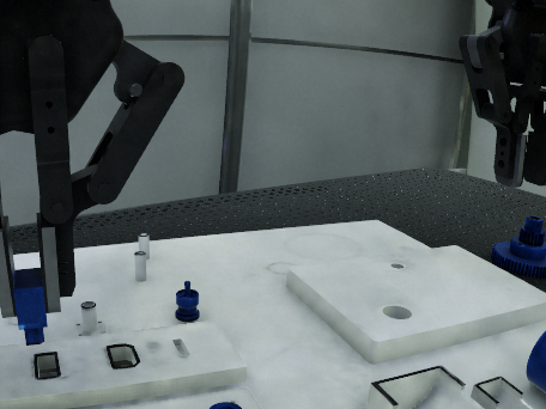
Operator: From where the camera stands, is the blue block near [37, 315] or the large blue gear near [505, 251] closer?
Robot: I'd say the blue block.
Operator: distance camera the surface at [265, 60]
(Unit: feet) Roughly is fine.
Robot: I'd say 5 feet.
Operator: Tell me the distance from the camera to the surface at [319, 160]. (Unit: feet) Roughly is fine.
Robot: Approximately 6 feet.
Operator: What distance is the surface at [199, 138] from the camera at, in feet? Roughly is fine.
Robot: It's roughly 5 feet from the lens.
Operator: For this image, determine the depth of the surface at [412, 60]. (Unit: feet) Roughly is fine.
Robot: The surface at [412, 60] sits about 6 feet away.
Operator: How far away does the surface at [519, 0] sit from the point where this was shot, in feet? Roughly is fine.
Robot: Around 1 foot.
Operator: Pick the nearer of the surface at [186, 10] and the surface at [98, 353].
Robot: The surface at [98, 353] is closer.
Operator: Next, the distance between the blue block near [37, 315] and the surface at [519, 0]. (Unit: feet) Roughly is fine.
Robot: Close to 1 foot.
